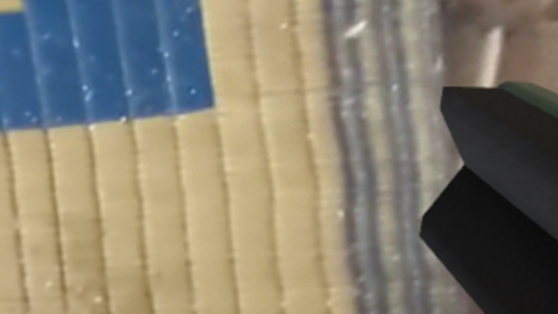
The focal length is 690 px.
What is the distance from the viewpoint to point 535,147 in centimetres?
7.3

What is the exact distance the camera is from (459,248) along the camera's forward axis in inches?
3.52

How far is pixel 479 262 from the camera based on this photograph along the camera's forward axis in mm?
86

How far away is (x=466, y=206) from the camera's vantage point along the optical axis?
0.303 ft

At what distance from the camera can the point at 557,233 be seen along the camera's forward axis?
0.253 ft

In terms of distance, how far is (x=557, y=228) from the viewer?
7.6cm

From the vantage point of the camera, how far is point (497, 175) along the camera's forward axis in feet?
0.280

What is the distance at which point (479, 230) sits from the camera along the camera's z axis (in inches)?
3.48

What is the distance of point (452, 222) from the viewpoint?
93mm
